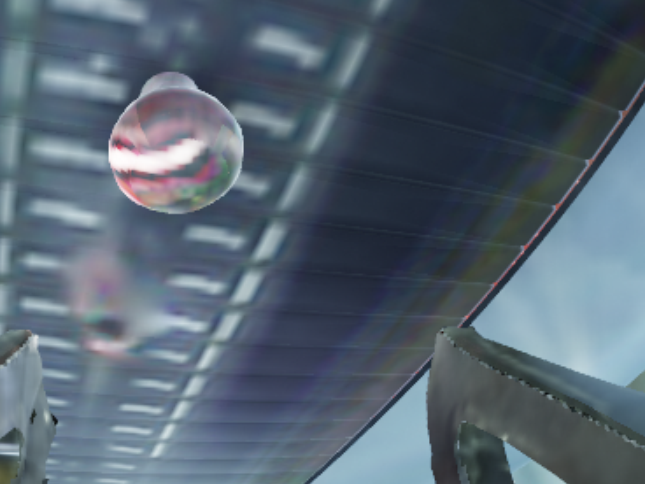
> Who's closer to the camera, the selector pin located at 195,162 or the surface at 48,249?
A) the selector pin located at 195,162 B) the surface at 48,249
A) the selector pin located at 195,162
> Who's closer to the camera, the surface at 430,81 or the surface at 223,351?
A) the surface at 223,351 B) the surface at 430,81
B) the surface at 430,81
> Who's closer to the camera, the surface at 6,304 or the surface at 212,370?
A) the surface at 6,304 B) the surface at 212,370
A) the surface at 6,304
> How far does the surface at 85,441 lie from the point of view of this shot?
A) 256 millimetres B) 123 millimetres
A) 256 millimetres
